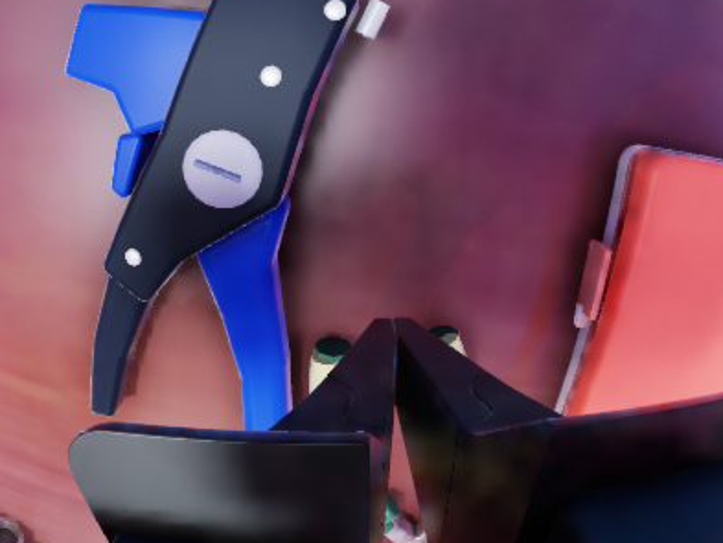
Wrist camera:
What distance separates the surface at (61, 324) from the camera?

Approx. 6.0 in

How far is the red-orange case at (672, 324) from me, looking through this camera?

Approx. 5.2 in

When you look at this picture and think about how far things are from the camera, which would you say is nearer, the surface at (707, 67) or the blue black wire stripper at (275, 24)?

The blue black wire stripper at (275, 24)

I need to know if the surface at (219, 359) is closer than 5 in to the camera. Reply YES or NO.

NO

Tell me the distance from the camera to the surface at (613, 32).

Approx. 4.6 in

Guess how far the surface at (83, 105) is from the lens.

Approx. 4.8 in

